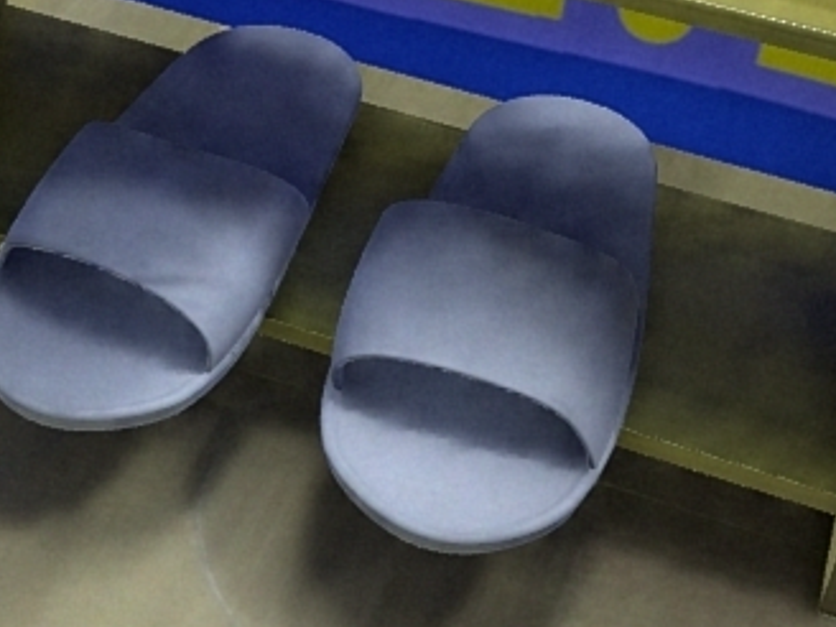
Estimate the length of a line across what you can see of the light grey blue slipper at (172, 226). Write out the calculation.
True size ~ 10.0 cm
Endpoints: (58, 158), (277, 289)
Size in pixels = sqrt((277 - 58)**2 + (289 - 158)**2) = 255 px
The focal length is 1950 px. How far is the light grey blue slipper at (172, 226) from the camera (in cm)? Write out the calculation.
Distance = focal length * true size / size in pixels = 1950 * 10.0 / 255 = 76.5 cm
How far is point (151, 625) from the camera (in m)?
0.682
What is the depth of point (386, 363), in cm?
70.3
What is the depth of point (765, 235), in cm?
79.2
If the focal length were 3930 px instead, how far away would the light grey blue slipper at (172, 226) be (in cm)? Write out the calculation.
Distance = focal length * true size / size in pixels = 3930 * 10.0 / 255 = 154.1 cm
